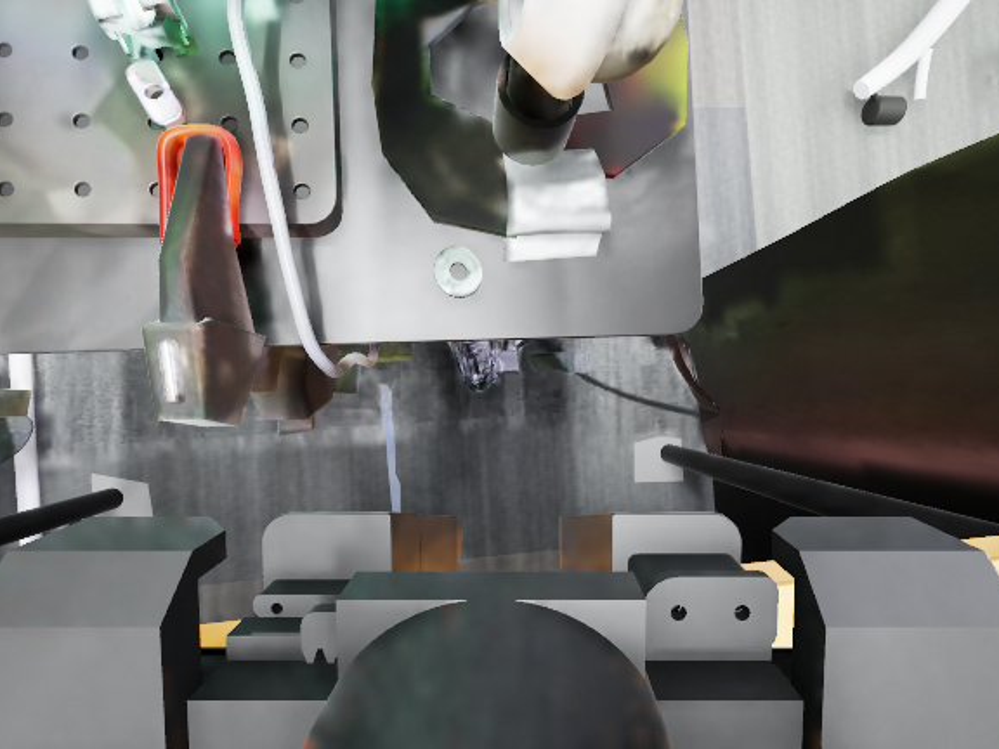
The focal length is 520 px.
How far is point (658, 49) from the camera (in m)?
0.131
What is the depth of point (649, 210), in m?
0.229
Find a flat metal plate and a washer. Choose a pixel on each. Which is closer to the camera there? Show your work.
Flat metal plate: pixel (169, 103), depth ≈ 19.1 cm
Washer: pixel (443, 262), depth ≈ 21.5 cm
Compare the depths: 19.1 < 21.5
Closer to the camera: flat metal plate
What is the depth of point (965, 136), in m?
1.202
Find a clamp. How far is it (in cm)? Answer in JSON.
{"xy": [198, 378], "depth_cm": 16.1}
